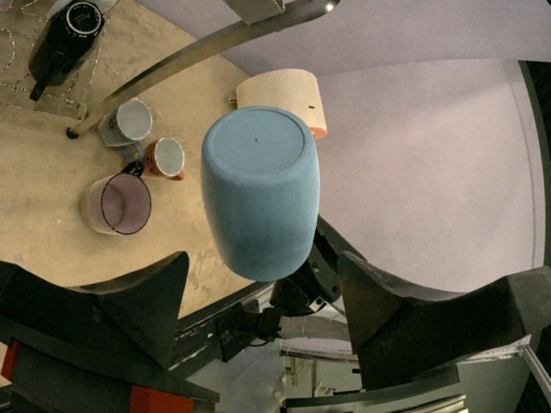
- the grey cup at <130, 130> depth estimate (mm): 395
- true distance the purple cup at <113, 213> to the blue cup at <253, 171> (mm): 386
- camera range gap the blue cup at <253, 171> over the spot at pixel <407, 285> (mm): 24
